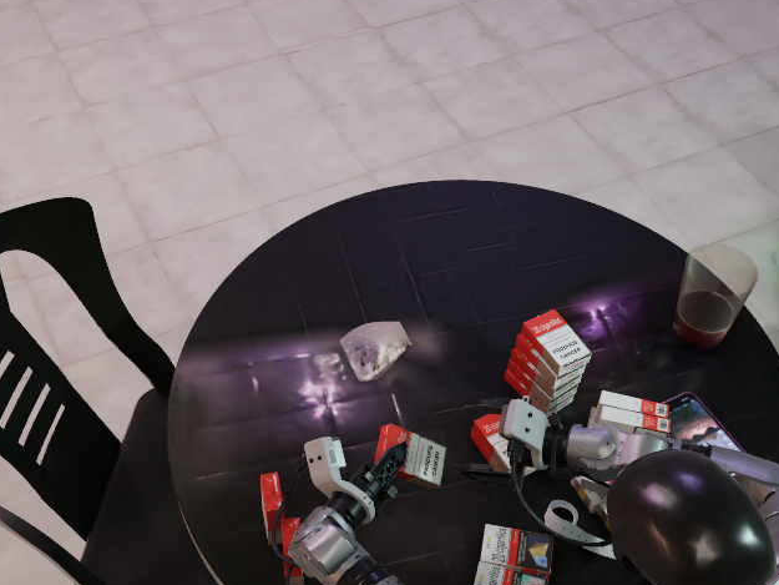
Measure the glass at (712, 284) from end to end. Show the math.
True size ≈ 16.1 cm
Endpoints: (680, 338), (735, 247)
Size in pixels = sqrt((735 - 680)^2 + (338 - 247)^2) = 106 px
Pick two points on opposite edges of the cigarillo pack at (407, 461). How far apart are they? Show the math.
True size ≈ 5.9 cm
Endpoints: (401, 477), (419, 435)
Size in pixels = sqrt((419 - 401)^2 + (477 - 435)^2) = 46 px
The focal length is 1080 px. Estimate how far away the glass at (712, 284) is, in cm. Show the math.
Distance = focal length * true size / size in pixels = 1080 * 16.1 / 106 = 164.0 cm
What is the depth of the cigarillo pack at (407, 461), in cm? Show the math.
Distance = focal length * true size / size in pixels = 1080 * 5.9 / 46 = 138.5 cm
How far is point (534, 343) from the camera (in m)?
1.540
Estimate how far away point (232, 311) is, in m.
1.704
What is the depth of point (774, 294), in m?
2.754
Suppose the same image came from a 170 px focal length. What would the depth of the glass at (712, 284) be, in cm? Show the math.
Distance = focal length * true size / size in pixels = 170 * 16.1 / 106 = 25.8 cm
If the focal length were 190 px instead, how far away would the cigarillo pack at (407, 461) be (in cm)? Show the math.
Distance = focal length * true size / size in pixels = 190 * 5.9 / 46 = 24.4 cm
